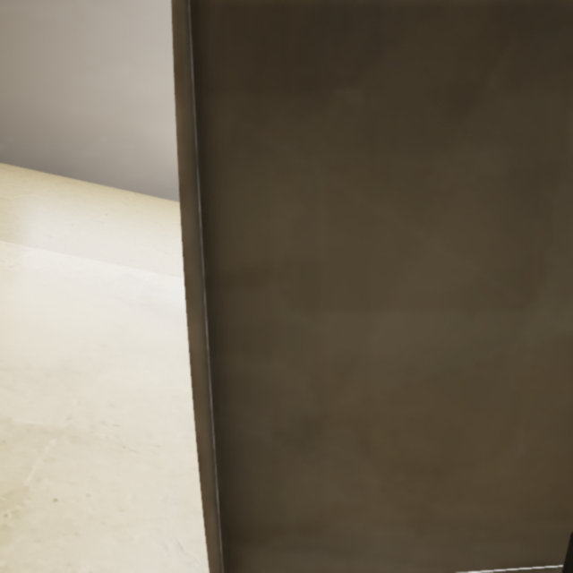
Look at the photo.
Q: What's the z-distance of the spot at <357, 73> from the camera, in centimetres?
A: Close to 15.1 centimetres.
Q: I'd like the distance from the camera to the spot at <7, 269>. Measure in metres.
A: I'd say 1.344 metres.
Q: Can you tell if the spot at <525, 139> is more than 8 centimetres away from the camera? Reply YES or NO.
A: YES
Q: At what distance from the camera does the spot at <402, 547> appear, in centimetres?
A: I'd estimate 19.8 centimetres.
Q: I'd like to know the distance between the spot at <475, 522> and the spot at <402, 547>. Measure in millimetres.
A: About 25 millimetres apart.
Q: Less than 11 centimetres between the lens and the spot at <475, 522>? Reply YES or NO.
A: NO
